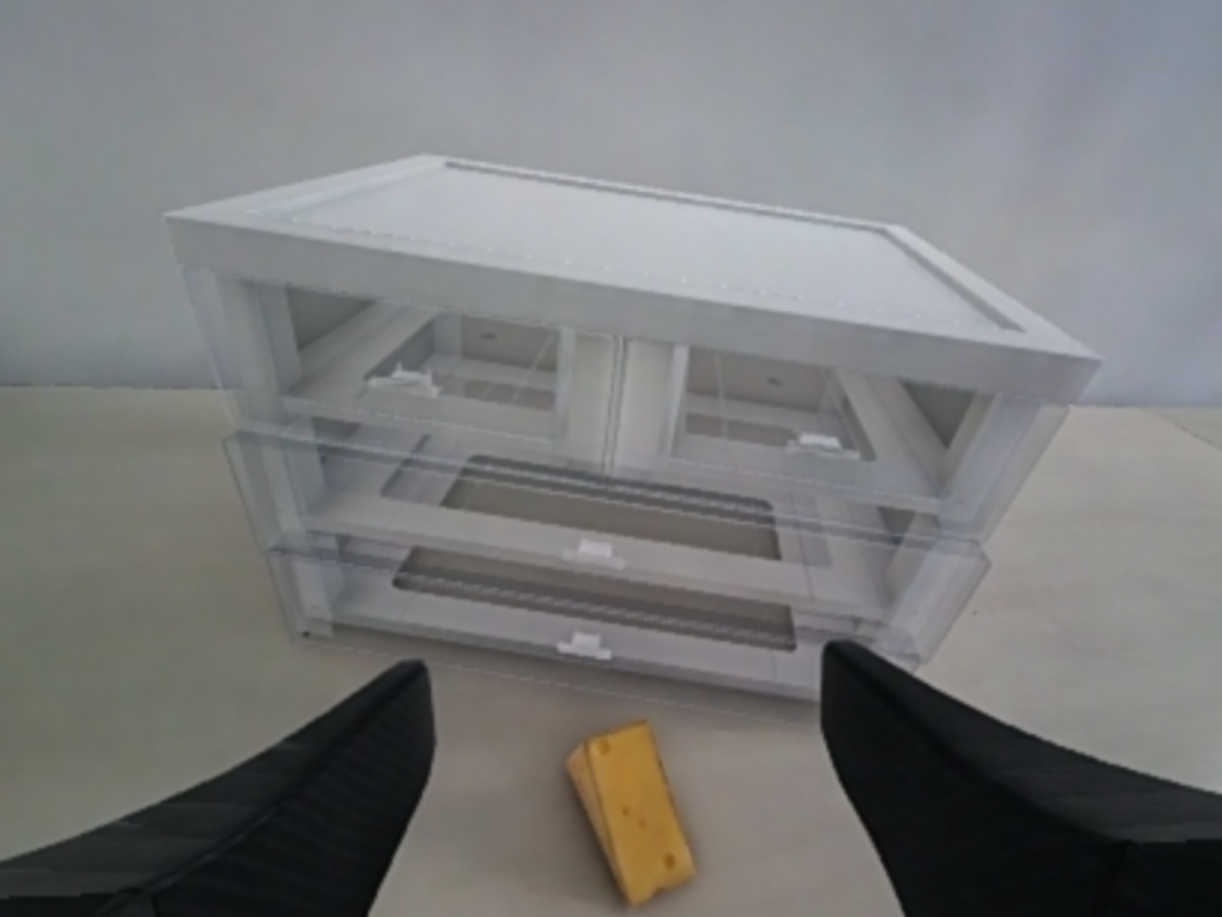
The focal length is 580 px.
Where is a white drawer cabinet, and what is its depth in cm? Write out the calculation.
Location: (591, 513)
Endpoints: (212, 369), (1012, 502)
Size in the image = sqrt((1012 - 212)**2 + (502 - 369)**2) = 811 px
Physical size ~ 35.5 cm
Depth = focal length * physical size / size in the image = 580 * 35.5 / 811 = 25.4 cm
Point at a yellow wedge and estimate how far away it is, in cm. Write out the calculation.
Location: (636, 828)
Endpoints: (603, 734), (670, 890)
Size in the image = sqrt((670 - 603)**2 + (890 - 734)**2) = 170 px
Physical size ~ 7.2 cm
Depth = focal length * physical size / size in the image = 580 * 7.2 / 170 = 24.6 cm
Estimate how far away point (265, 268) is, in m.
0.218
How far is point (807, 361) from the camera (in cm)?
21.8
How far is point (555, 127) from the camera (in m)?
0.496
